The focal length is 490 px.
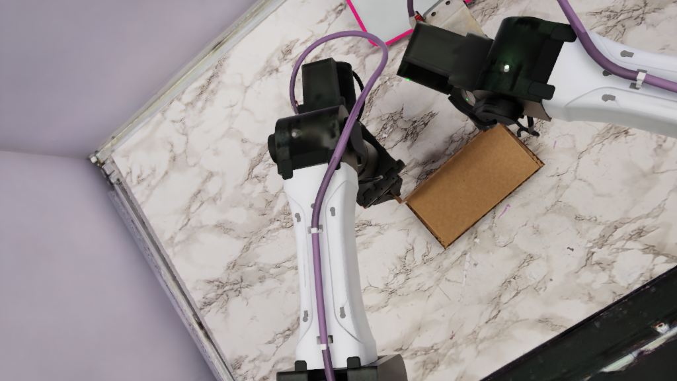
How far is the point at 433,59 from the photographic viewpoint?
0.46m

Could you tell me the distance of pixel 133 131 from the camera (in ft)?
3.19

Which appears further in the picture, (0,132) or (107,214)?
(107,214)

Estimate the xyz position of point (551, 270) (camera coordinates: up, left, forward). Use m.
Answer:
(-0.118, -0.316, 0.726)

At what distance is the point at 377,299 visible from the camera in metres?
0.80

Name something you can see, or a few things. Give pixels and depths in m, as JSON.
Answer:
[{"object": "brown cardboard box", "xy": [471, 183], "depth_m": 0.704}]

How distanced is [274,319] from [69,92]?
51.2 cm

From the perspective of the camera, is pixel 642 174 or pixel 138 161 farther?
pixel 138 161

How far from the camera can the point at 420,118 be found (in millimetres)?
791

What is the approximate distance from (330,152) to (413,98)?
386 millimetres

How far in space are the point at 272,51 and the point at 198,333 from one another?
1.771 feet

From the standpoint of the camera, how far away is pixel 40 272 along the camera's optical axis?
75.1cm

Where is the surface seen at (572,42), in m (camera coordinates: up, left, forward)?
(0.114, -0.181, 0.378)

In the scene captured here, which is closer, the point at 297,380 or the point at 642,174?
the point at 297,380

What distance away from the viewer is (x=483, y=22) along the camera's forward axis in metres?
0.77

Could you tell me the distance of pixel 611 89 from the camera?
1.181 ft

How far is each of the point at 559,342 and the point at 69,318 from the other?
735 millimetres

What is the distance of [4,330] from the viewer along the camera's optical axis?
65.2 cm
